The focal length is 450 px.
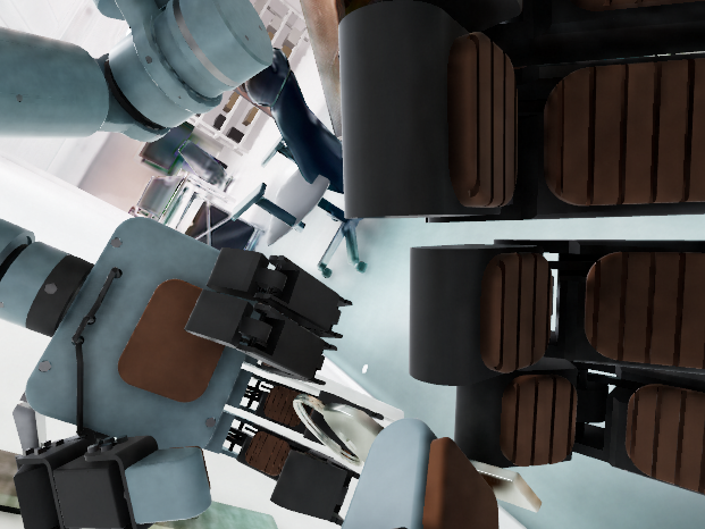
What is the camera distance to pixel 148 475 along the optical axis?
0.156m

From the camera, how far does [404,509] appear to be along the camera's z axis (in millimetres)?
66

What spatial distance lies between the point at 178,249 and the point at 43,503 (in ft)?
0.417

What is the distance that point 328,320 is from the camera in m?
0.226

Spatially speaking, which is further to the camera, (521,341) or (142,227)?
(142,227)

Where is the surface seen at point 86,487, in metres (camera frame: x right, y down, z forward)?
(-0.098, 0.082, 0.164)

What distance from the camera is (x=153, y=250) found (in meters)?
0.239

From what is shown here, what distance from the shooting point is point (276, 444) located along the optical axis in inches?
9.26

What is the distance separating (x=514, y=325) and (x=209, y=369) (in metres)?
0.204

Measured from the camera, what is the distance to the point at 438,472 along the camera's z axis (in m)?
0.069

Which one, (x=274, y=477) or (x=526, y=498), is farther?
(x=274, y=477)

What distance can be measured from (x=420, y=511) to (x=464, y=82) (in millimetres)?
58

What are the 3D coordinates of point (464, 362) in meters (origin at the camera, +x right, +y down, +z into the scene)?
(0.016, 0.014, 0.063)

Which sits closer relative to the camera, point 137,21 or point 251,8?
point 137,21

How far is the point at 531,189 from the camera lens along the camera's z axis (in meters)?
0.062

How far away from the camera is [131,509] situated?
0.158 m

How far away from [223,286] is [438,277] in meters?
0.158
